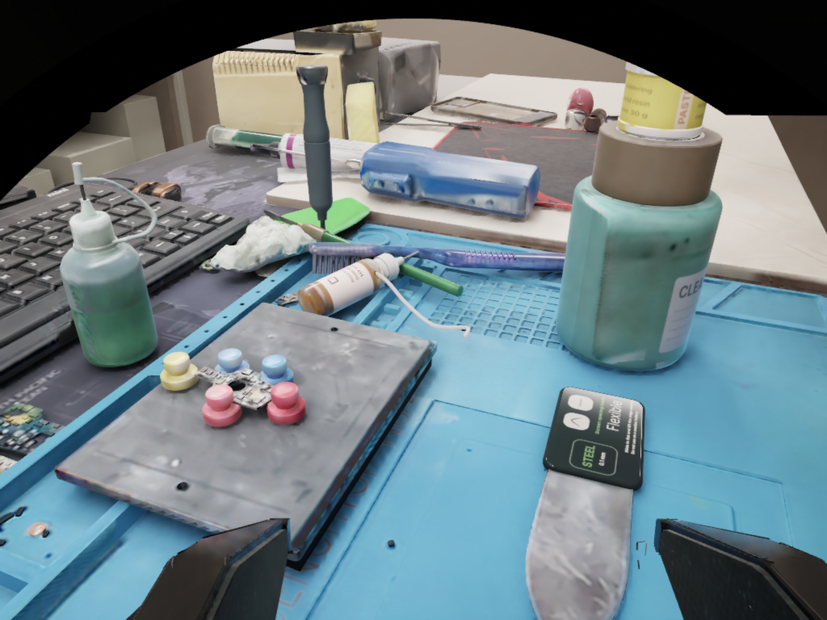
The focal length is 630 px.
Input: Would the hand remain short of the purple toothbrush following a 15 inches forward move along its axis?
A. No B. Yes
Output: A
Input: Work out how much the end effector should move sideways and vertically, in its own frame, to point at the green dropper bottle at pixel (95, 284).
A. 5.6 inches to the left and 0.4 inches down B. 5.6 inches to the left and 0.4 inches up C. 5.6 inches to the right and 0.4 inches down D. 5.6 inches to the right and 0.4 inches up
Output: B
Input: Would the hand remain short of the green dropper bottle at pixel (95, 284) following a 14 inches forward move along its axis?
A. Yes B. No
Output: B
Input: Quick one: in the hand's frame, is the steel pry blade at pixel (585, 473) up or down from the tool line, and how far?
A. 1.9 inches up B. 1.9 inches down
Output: B
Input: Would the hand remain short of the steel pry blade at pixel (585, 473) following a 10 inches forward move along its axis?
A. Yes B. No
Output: B
